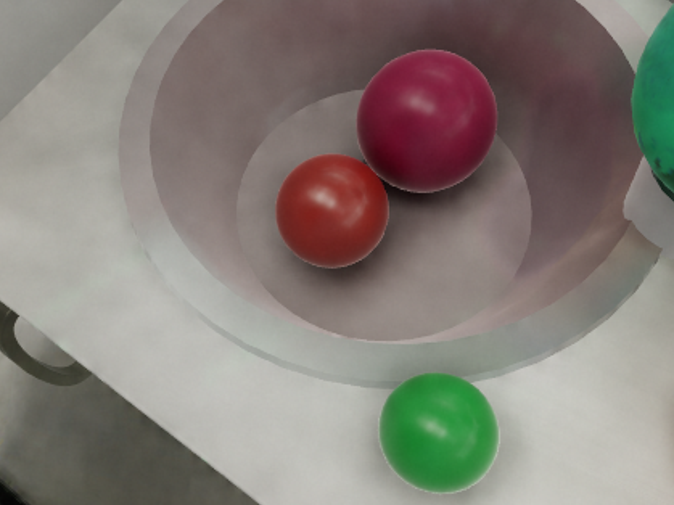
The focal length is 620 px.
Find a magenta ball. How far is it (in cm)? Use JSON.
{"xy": [406, 137], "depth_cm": 20.5}
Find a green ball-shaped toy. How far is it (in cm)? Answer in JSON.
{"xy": [441, 420], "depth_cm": 13.4}
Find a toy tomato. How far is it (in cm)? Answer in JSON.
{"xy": [337, 214], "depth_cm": 19.9}
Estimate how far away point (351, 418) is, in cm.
15.8
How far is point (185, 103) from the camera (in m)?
0.216
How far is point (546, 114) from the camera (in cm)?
22.6
